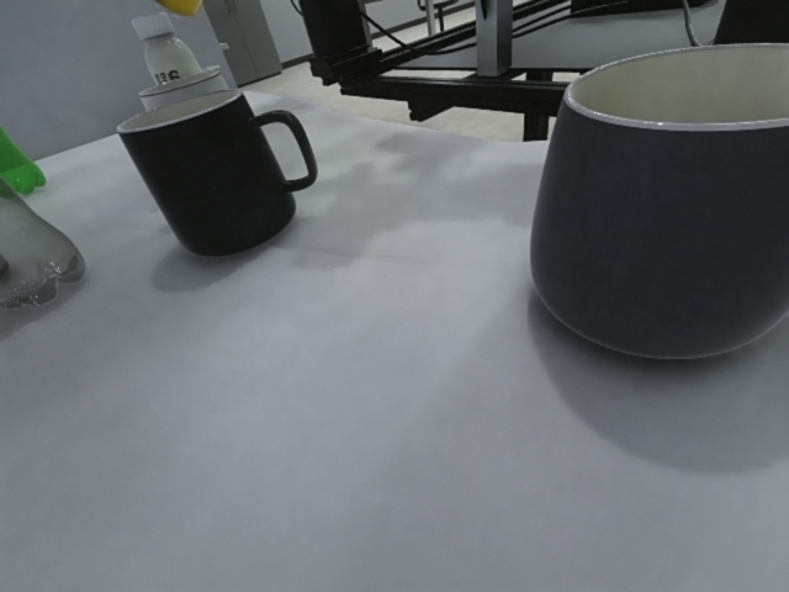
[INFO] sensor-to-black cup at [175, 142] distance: 21.3 cm
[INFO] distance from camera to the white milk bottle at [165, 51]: 41.3 cm
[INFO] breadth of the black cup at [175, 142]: 10.9 cm
